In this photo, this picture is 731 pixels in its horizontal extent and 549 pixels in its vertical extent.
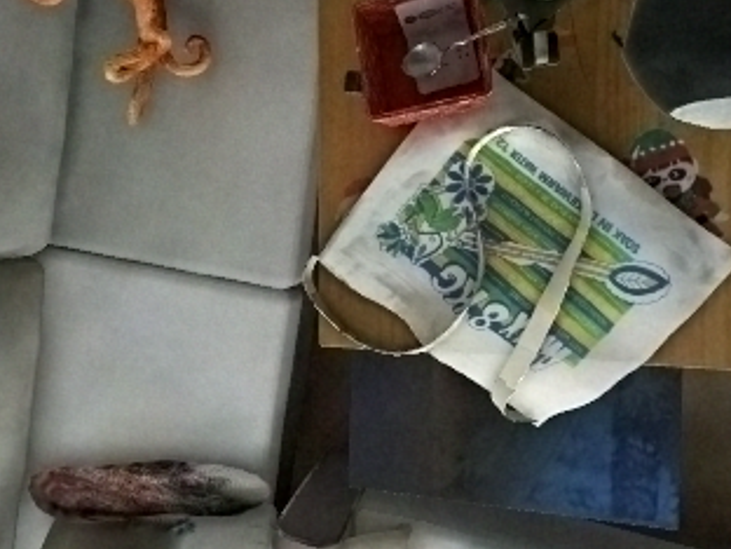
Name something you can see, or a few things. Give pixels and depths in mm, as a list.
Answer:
- white printed tote bag (603, 315): 745 mm
- mottled cushion (132, 482): 1419 mm

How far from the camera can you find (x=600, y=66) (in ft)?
2.368

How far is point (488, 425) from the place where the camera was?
4.335 feet

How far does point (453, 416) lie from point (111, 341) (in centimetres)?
75.2

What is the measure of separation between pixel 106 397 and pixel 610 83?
1.225 metres

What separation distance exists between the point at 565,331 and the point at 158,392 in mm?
983

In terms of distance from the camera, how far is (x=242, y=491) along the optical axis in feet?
4.543

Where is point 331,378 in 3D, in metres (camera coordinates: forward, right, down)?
(1.820, -0.097, 0.273)

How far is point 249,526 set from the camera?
1383 mm

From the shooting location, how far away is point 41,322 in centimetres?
147.1

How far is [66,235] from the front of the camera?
1463 millimetres

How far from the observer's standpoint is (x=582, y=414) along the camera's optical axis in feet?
4.214

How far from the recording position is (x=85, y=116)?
1.415 meters

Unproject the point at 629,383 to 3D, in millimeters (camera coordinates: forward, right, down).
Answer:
(1262, 473, 191)

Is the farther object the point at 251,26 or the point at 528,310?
the point at 251,26

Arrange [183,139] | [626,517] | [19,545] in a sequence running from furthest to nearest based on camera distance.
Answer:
[19,545]
[183,139]
[626,517]

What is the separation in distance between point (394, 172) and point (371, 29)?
0.542ft

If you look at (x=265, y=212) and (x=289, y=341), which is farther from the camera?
(x=289, y=341)
